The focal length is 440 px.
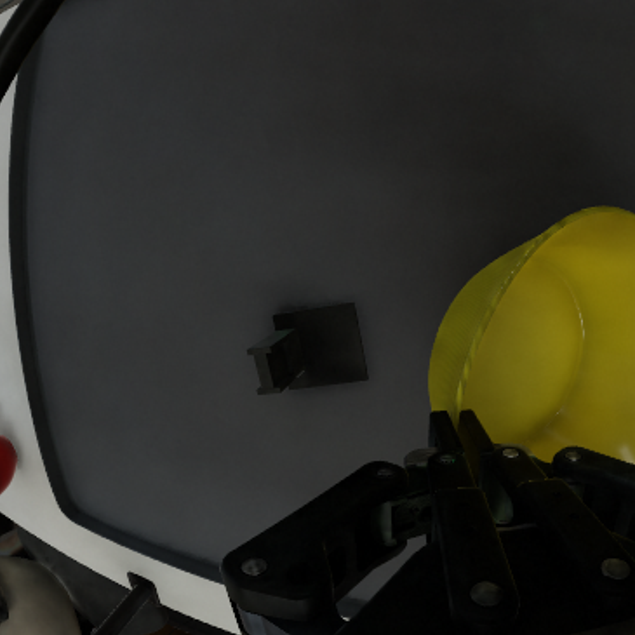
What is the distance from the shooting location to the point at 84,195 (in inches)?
14.27

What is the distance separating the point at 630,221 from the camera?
0.165m

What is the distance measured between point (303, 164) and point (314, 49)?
8.7 centimetres

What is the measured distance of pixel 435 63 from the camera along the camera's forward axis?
25.2cm

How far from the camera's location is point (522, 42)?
0.230 meters

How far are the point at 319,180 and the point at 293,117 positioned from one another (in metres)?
0.051

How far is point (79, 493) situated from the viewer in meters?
0.468

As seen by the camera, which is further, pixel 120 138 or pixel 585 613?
pixel 120 138

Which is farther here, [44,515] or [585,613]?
[44,515]

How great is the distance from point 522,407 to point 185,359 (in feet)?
0.877

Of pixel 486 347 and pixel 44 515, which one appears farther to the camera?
pixel 44 515

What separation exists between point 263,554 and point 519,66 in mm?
301

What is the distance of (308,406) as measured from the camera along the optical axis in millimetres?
336

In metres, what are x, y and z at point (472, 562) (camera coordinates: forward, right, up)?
(0.068, 0.028, -0.045)

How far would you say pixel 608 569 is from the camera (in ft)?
0.187

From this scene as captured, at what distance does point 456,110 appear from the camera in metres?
0.256

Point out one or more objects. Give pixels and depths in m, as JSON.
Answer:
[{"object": "small black stand", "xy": [300, 338], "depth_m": 0.318}]

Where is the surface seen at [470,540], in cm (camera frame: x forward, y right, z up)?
(7.4, 2.9, -4.4)
